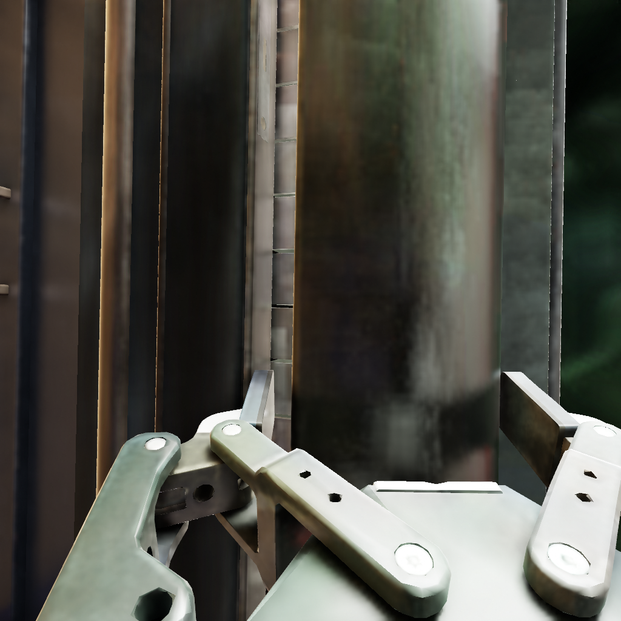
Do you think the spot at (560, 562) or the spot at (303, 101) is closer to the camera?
The spot at (560, 562).
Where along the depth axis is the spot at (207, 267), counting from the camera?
Around 157 mm.
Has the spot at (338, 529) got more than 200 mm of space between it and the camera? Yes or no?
No.
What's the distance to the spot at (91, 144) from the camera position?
Around 175 mm.
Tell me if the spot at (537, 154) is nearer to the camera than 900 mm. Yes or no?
Yes.
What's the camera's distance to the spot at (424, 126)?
Around 127 mm.
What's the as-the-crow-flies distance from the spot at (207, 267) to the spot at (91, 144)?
Around 79 mm.
